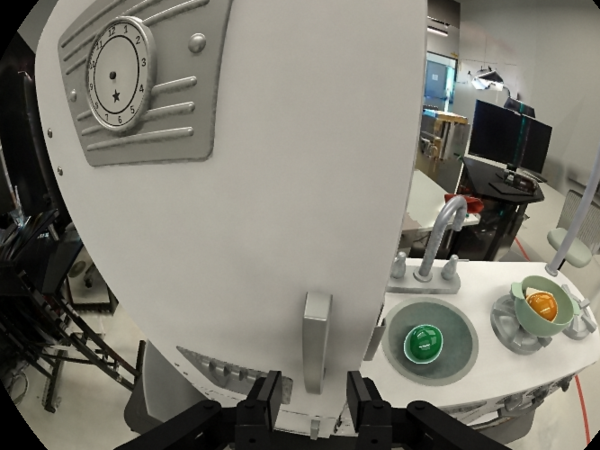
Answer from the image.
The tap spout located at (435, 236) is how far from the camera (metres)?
0.336 m.
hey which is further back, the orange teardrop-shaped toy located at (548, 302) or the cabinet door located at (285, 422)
The cabinet door.
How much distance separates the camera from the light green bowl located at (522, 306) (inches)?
9.5 in.
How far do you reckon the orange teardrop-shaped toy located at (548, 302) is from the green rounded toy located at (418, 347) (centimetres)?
21.6 cm.
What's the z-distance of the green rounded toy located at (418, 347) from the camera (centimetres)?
30.3 cm.
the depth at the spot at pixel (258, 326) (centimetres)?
15.6 cm.
